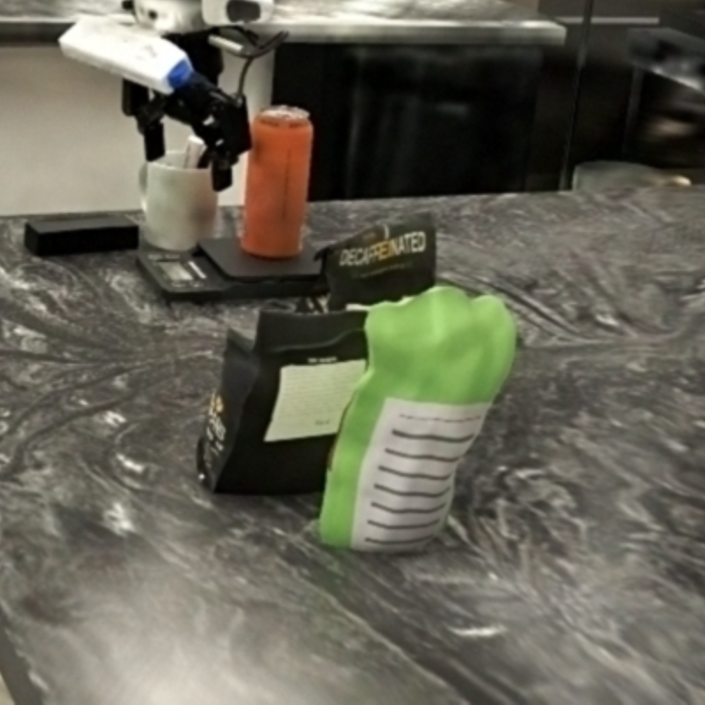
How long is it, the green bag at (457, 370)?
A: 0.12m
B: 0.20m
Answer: B: 0.20m
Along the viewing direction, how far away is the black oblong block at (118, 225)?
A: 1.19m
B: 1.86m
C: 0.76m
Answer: B: 1.86m
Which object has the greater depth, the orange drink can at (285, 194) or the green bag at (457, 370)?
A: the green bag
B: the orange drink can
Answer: B: the orange drink can
